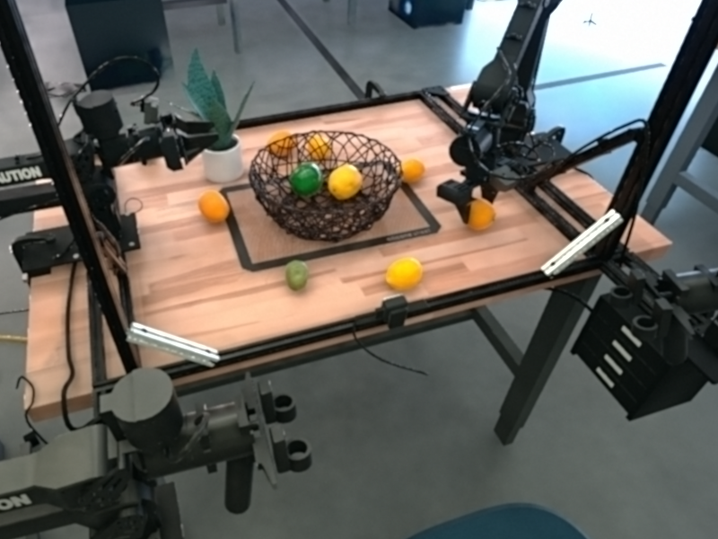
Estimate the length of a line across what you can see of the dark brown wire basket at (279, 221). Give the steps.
Actual span ≈ 28.7 cm
Edge pixels: (248, 179), (395, 192)
Apparent span = √((395 - 248)² + (192 - 179)²) = 148 px
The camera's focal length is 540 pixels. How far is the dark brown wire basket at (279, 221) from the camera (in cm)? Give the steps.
Distance = focal length · actual span / apparent span = 540 · 28.7 / 148 = 104.7 cm
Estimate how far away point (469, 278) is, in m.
1.012
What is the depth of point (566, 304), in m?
1.235
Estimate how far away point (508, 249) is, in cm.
107.1
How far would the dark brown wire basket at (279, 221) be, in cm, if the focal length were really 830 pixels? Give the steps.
Distance = focal length · actual span / apparent span = 830 · 28.7 / 148 = 161.0 cm
